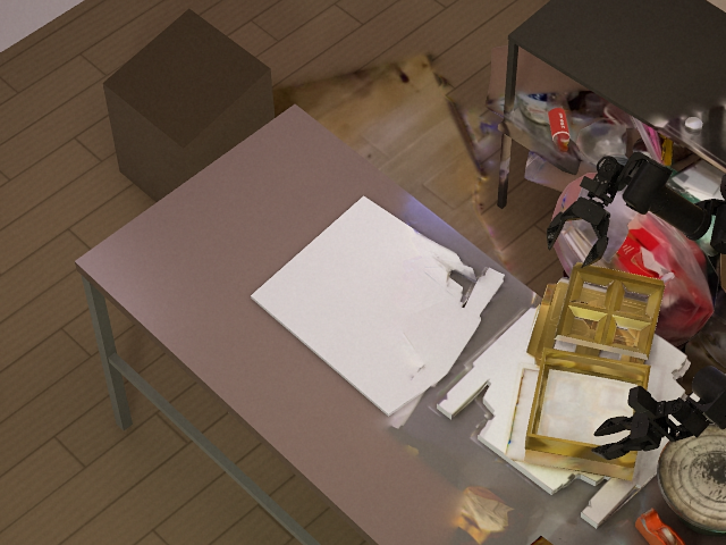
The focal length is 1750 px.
Could you estimate how far the red container near (553, 115) is from the camera? (Unit: meters) Reply in plain English.
=> The camera depth at the red container near (553, 115) is 5.32 metres.
Tell me the distance between the camera and the gold box tray near (619, 474). (Unit: meters) Reply in plain English.
=> The z-distance from the camera to the gold box tray near (619, 474) is 4.14 metres.
What distance separates the orange tape dispenser near (656, 534) from the camera? (Unit: meters) Reply in plain English.
=> The orange tape dispenser near (656, 534) is at a depth of 4.03 metres.
